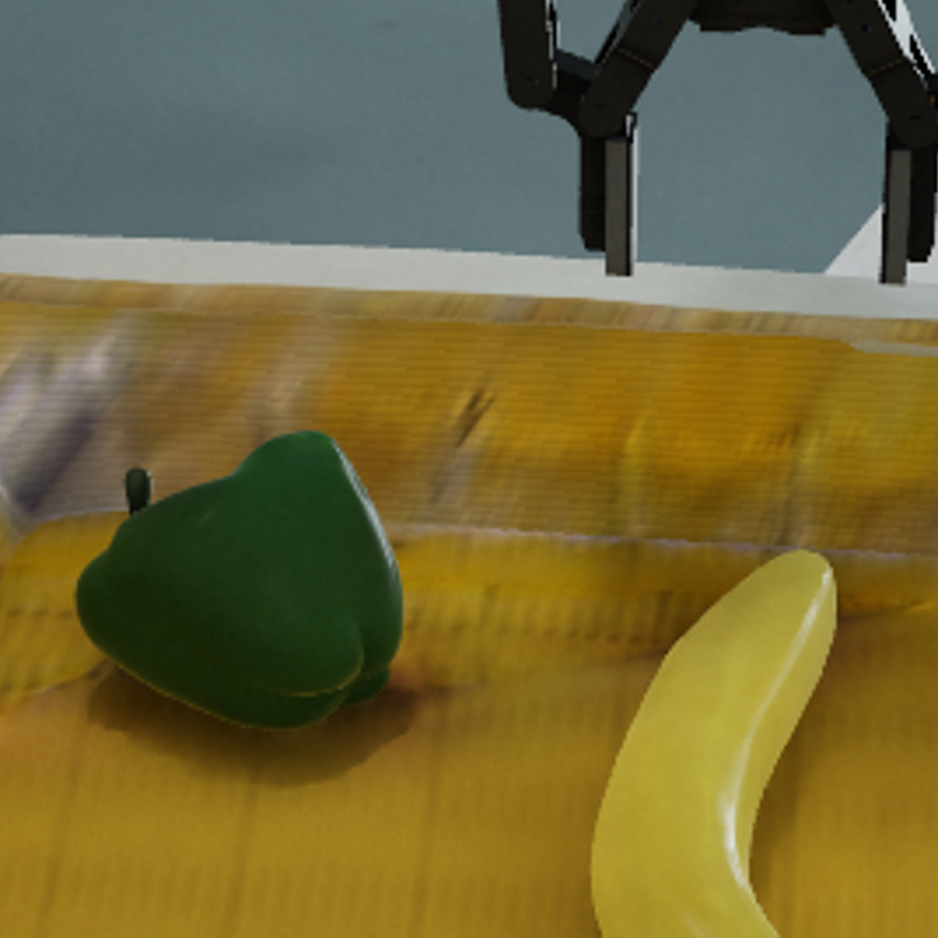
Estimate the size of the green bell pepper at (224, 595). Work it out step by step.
True size ≈ 8.0 cm
Edges: (80, 628), (395, 558)
Apparent size = √((395 - 80)² + (628 - 558)²) = 323 px
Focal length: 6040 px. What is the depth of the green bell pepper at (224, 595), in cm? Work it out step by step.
Depth = focal length × true size / apparent size = 6040 × 8.0 / 323 = 149.6 cm
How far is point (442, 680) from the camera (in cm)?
154.5
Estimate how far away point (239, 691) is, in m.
1.502
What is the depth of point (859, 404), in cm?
159.0
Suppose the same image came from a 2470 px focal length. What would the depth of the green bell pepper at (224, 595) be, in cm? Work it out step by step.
Depth = focal length × true size / apparent size = 2470 × 8.0 / 323 = 61.2 cm
